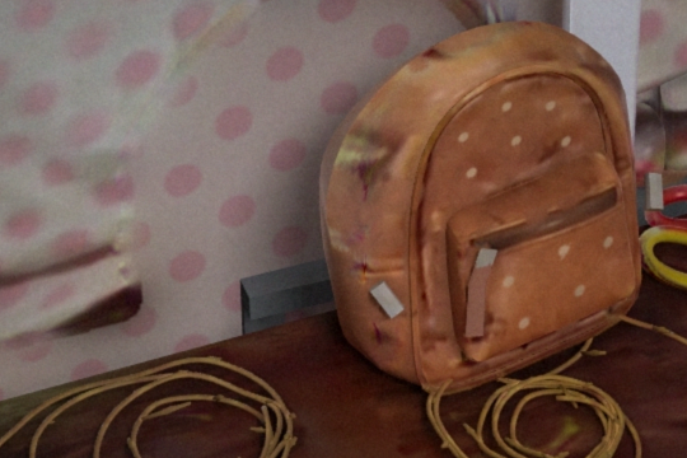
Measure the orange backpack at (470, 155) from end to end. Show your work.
True size ≈ 22.0 cm
Edges: (447, 38), (514, 371)
Size in the image = √((514 − 447)² + (371 − 38)²) = 340 px
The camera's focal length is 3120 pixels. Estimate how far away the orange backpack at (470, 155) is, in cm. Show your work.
Distance = focal length × true size ÷ size in the image = 3120 × 22.0 ÷ 340 = 201.9 cm
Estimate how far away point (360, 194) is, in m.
1.913
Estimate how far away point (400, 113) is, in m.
1.904
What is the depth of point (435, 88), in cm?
190.2
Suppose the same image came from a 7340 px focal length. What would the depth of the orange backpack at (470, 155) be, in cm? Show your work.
Distance = focal length × true size ÷ size in the image = 7340 × 22.0 ÷ 340 = 474.9 cm
